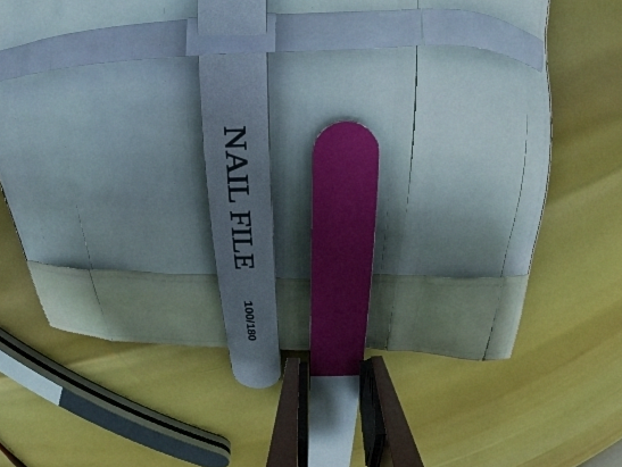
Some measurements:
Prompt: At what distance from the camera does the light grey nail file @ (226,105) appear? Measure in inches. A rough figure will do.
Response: 4

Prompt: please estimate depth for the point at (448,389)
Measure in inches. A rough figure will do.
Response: 7

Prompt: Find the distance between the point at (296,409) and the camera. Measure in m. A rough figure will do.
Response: 0.11

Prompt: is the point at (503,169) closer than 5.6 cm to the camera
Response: No.

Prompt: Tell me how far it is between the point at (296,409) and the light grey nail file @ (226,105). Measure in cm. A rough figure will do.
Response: 9

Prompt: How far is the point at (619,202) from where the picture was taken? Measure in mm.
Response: 135

